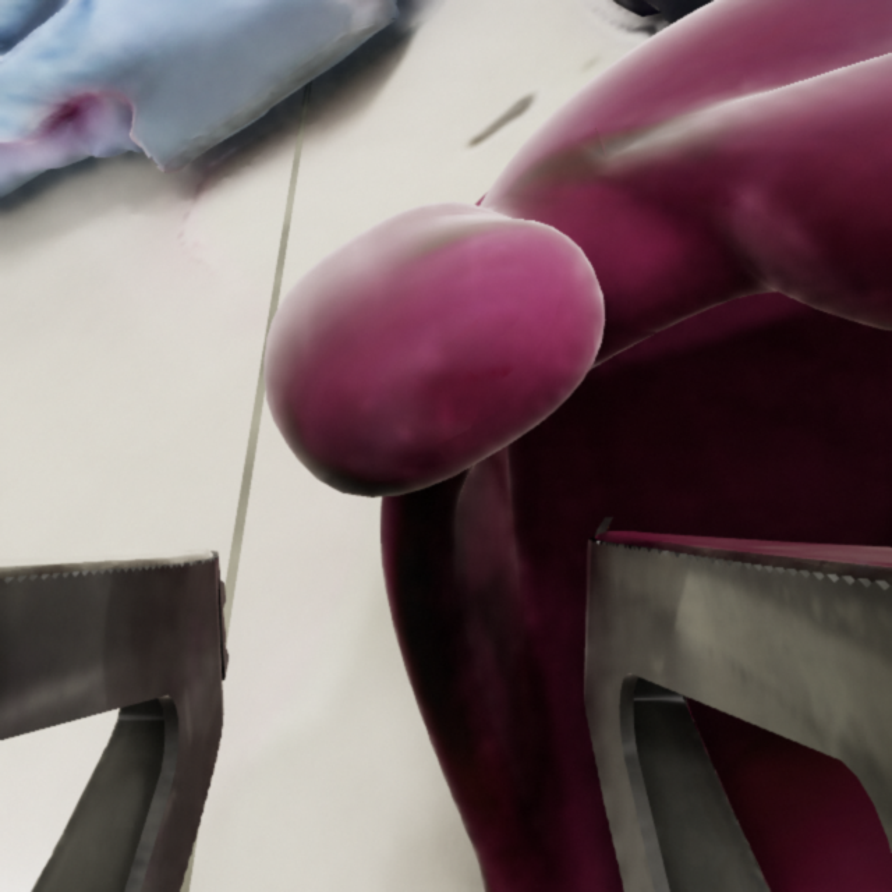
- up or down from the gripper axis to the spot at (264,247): up
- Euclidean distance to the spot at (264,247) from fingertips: 15.5 cm
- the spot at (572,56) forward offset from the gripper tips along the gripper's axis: 15.9 cm
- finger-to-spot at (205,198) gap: 19.6 cm
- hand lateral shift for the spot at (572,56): 3.4 cm to the right
